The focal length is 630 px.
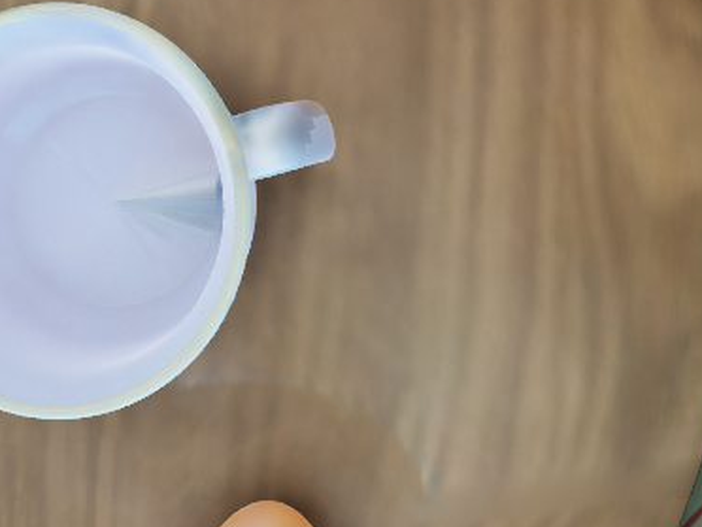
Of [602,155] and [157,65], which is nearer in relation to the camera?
[157,65]

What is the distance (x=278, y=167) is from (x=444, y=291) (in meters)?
0.059

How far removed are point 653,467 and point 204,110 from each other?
0.445 ft

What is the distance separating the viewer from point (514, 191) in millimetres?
127

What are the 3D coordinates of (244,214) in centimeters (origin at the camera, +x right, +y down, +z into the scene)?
(-1.3, -0.6, 7.6)

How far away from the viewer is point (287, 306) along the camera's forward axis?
12.4 centimetres

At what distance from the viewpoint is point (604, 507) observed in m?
0.141

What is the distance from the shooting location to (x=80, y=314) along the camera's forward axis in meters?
0.114

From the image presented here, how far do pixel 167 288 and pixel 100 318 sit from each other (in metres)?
0.014

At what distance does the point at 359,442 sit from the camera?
13.0 centimetres

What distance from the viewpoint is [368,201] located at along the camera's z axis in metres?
0.123

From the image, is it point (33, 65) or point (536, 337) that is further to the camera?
point (536, 337)

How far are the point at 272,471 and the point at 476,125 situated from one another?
8.4 cm

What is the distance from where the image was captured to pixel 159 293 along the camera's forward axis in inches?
4.63

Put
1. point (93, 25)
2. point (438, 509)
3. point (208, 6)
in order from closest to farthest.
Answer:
point (93, 25) → point (208, 6) → point (438, 509)

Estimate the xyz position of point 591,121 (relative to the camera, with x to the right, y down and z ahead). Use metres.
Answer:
(0.052, -0.031, 0.127)

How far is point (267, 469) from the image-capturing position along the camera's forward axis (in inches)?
5.04
